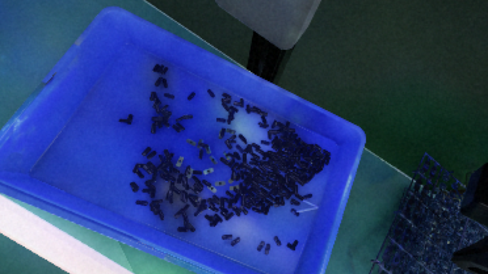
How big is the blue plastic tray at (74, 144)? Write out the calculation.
True span ≈ 46.9 cm
Edge pixels: (34, 89), (342, 215)
Apparent span = √((342 - 34)² + (215 - 89)²) = 333 px
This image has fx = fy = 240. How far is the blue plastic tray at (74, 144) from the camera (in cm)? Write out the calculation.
Depth = focal length · true span / apparent span = 240 · 46.9 / 333 = 33.8 cm
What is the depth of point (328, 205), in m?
0.395
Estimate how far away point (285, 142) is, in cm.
42.9
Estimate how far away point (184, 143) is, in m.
0.397
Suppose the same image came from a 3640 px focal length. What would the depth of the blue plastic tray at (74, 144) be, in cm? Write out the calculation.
Depth = focal length · true span / apparent span = 3640 · 46.9 / 333 = 512.7 cm
